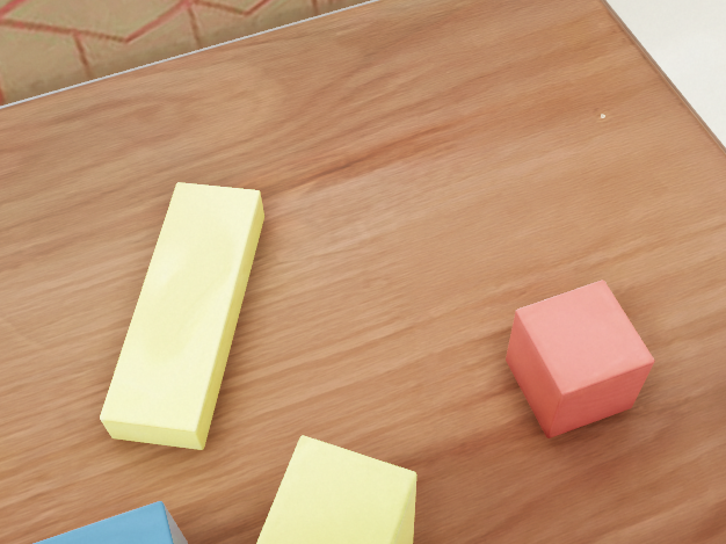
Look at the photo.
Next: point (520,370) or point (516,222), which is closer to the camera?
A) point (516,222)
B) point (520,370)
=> B)
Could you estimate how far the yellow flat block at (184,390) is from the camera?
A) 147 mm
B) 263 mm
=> B)
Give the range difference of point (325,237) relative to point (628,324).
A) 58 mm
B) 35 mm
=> A)
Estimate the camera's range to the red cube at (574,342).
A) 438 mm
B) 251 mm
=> B)
